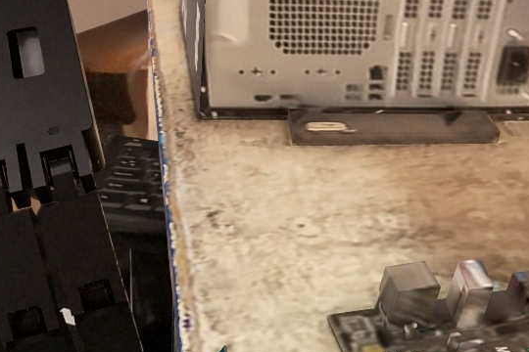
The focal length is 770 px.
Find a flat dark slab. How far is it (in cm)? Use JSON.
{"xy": [320, 122], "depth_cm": 60.9}
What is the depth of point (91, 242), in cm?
38.8
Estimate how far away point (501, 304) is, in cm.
43.7
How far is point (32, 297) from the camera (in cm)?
38.2
